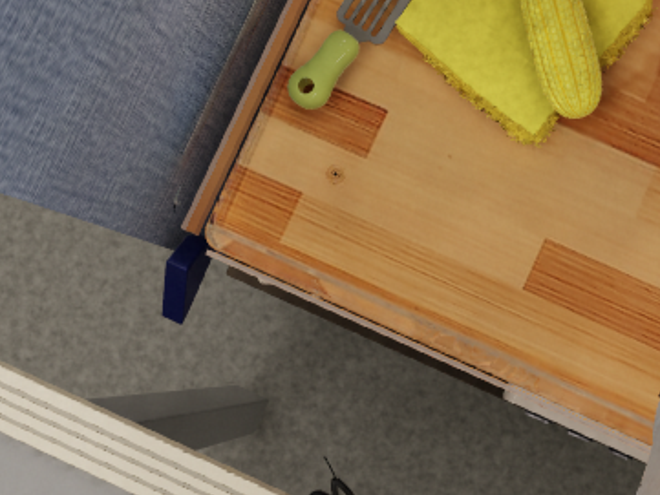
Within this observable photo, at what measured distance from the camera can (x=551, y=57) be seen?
2.552 ft

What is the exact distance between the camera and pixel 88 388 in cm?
175.6

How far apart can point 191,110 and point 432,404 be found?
95.4 centimetres

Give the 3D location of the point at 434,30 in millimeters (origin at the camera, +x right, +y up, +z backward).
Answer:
(58, 121, -815)

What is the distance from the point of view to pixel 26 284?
1774 millimetres

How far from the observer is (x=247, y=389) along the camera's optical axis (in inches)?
68.07

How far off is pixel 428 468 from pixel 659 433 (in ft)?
3.963

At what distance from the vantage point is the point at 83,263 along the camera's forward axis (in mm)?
1768

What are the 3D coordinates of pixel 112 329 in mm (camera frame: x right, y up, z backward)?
(-252, -96, -1758)

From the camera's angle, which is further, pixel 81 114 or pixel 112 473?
pixel 112 473

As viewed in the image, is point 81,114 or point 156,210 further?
point 156,210

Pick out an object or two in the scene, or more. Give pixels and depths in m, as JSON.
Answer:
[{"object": "slotted spatula", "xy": [348, 41], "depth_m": 0.812}]

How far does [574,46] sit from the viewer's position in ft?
2.545

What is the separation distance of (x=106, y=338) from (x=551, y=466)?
1.760 ft

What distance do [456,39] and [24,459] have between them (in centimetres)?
33.1

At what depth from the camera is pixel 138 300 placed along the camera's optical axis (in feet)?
5.765

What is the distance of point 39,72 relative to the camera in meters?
0.583
